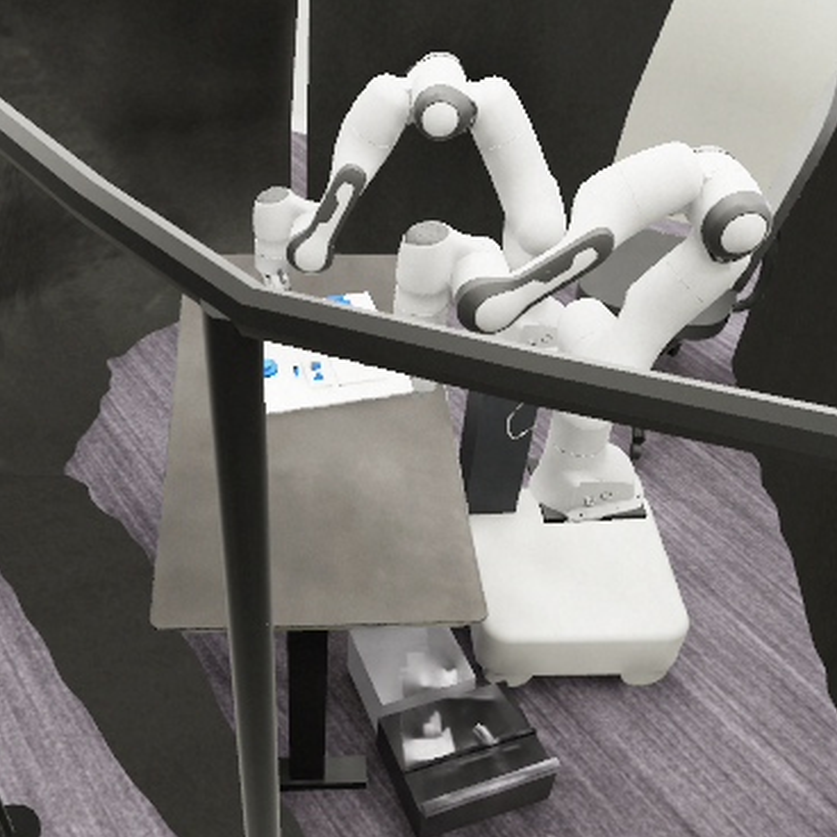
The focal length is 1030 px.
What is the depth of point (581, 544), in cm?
265.7
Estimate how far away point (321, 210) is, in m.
2.082
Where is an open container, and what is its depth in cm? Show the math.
Location: (501, 763)
Edges: (391, 782), (536, 734)
Span in pixels = √((536 - 391)² + (782 - 734)²) = 153 px
Real span ≈ 35.4 cm
Distance = focal length · real span / span in pixels = 1030 · 35.4 / 153 = 238.3 cm
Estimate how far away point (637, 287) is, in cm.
172.5
